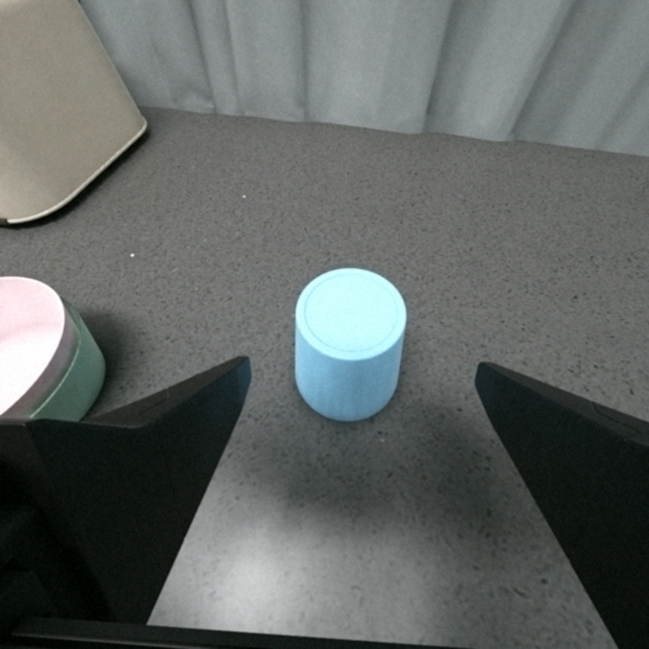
<question>Any idea how far the spot at pixel <390, 443> is from the blue cup at <343, 346>?</question>
<answer>90 millimeters.</answer>
<question>Which is at less depth: the blue cup at <343, 346> or the spot at pixel <470, 353>?</question>
<answer>The blue cup at <343, 346>.</answer>
<question>Give me the range from the camera to the spot at pixel <421, 208>.</question>
<answer>304 millimeters.</answer>
<question>So how far is the spot at pixel <421, 208> from the spot at pixel <639, 77>?</question>
<answer>258 millimeters.</answer>
